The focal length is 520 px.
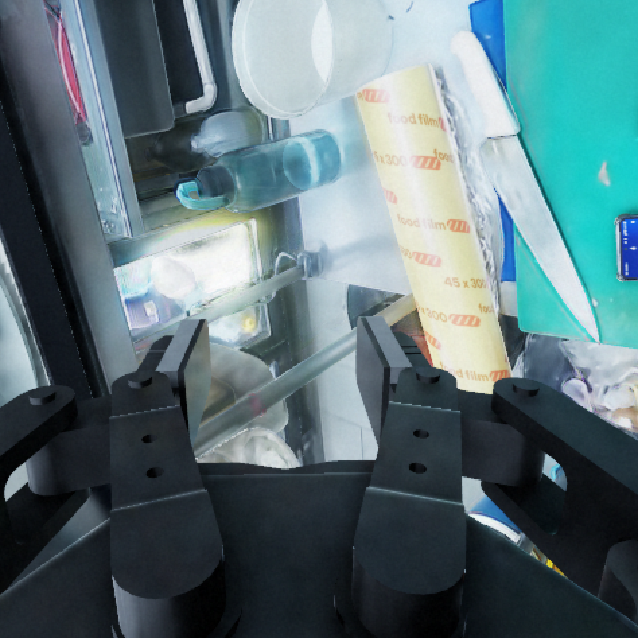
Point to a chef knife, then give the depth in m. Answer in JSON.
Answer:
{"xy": [557, 268], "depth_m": 0.681}

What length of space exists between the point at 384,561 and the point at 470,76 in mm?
691

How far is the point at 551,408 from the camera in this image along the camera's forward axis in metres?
0.103

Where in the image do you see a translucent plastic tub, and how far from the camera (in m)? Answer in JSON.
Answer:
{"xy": [284, 30], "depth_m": 0.759}

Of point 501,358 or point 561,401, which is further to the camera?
point 501,358

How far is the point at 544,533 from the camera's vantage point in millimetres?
100

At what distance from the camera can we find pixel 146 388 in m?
0.107

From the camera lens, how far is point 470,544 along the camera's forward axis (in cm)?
7.1

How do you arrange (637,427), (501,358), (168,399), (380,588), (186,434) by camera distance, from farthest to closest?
(637,427) → (501,358) → (168,399) → (186,434) → (380,588)

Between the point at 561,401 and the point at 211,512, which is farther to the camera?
the point at 561,401

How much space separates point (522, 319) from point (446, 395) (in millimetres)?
685

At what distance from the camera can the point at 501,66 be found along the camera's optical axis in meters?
0.649

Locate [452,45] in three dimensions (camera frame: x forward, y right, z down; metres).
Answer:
(0.641, 0.162, -0.334)

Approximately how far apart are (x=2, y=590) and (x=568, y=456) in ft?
0.325

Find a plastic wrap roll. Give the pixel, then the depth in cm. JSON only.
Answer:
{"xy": [448, 271], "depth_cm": 70.4}

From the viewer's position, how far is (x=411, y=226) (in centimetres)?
70.2

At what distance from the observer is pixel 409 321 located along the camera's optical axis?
1.454 metres

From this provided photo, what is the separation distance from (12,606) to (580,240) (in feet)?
2.304

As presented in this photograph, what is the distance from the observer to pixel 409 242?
714mm

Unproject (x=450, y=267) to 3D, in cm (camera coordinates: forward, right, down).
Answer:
(70.3, 17.2, -6.9)
